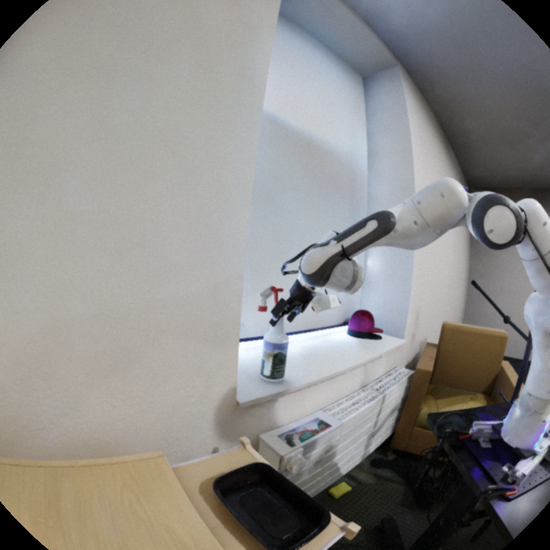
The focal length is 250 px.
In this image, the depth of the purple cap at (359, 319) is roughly 55 inches.
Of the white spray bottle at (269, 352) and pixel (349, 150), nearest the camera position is the white spray bottle at (269, 352).
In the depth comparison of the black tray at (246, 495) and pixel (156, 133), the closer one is the black tray at (246, 495).
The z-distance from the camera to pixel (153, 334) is 19 inches.
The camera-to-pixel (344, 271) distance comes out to 22 inches.
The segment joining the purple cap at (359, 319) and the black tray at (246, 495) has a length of 48 inches.
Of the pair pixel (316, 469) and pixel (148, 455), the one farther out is pixel (316, 469).
